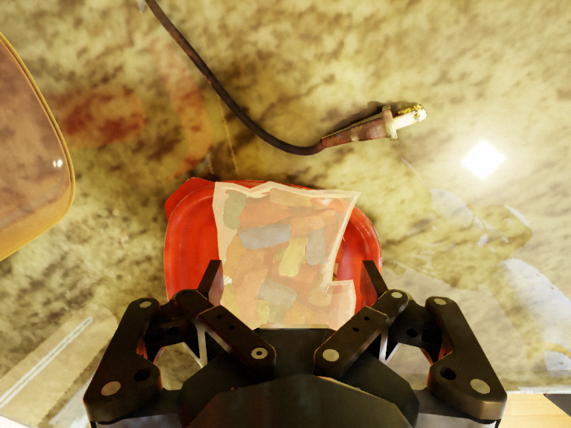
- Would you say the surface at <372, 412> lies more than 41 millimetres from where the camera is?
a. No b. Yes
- b
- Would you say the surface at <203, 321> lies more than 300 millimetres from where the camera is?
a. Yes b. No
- b
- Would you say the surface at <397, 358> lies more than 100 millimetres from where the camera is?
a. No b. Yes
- b
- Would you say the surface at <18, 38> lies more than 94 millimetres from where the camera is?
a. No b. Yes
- b
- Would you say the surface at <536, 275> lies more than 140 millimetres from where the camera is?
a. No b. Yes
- b
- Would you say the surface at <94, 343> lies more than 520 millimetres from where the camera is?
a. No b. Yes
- a
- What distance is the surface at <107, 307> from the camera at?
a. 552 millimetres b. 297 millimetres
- b
